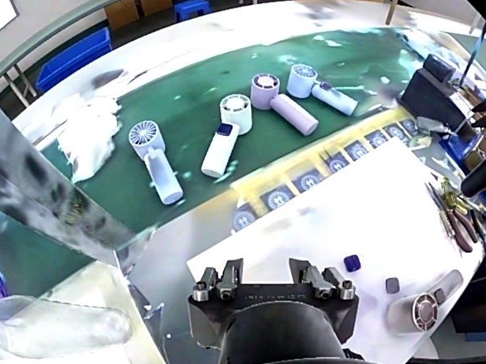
<question>Estimate depth: the fan near (270,99). No need to be exact. Reply in plain English.</question>
<answer>Somewhere near 42 cm.</answer>
<question>Relative to the gripper, how far over to the left or right is pixel (352,122)? No need to be exact. Reply in plain English.</question>
<answer>19 cm to the right or so.</answer>
<question>What left-right shift would put the TCP in line with pixel (175,162)? No need to be exact. Reply in plain English.</question>
<answer>It's 15 cm to the left.</answer>
<question>Which way to the fan near (270,99) from the tool tip, left or right? Reply in plain English.</question>
<answer>The answer is right.</answer>
<question>Vertical offset of pixel (95,177) w.r.t. gripper axis, end-effector frame. No need to be exact. Reply in plain English.</question>
<answer>Move 10 cm up.</answer>
<question>lateral offset of pixel (95,177) from the end effector's fingertips. No need to be exact. Reply in plain English.</question>
<answer>Around 33 cm to the left.</answer>
